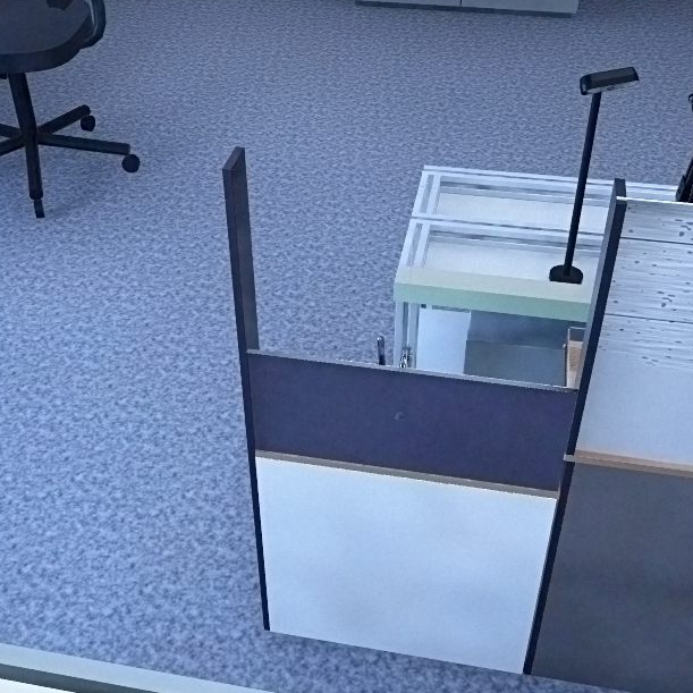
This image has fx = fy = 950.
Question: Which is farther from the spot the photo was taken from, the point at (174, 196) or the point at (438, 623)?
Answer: The point at (174, 196).

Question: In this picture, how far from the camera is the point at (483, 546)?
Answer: About 1.46 m.

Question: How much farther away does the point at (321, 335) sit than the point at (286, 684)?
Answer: It's 0.77 m farther away.

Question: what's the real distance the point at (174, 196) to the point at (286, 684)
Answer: Straight line: 1.74 m.

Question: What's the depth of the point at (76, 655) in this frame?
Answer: Depth: 1.67 m.

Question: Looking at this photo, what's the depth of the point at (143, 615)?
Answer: It's roughly 1.74 m from the lens.

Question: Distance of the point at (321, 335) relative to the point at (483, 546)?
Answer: Around 1.03 m.

